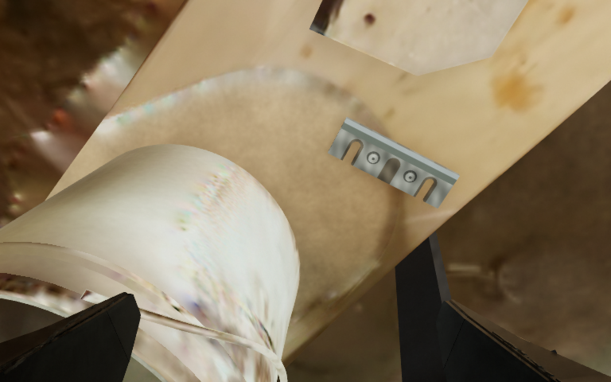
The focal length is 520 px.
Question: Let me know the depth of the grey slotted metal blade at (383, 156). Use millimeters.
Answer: 349 mm

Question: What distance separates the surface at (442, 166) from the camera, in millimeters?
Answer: 348 mm

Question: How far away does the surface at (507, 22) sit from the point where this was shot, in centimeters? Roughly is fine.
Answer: 28 cm

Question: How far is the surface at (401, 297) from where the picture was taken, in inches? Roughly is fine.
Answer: 24 in

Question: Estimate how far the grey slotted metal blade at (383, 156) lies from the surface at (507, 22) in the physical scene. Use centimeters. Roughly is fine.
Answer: 11 cm

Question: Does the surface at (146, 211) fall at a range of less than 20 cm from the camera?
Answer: no

